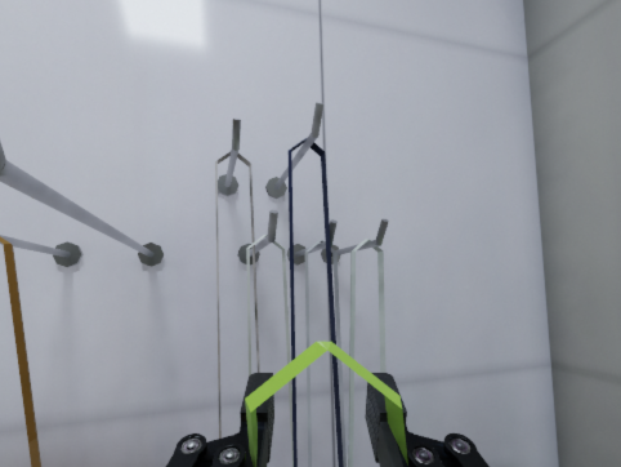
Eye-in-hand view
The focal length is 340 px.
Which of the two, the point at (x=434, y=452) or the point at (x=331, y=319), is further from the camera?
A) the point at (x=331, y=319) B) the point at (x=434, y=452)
A
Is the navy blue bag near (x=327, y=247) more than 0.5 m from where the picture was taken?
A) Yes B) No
B
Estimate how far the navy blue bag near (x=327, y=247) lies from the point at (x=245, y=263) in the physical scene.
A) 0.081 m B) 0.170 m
B
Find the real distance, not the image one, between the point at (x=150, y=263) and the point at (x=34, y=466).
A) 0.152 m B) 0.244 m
B
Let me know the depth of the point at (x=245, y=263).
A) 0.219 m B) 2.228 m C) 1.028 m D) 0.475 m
D
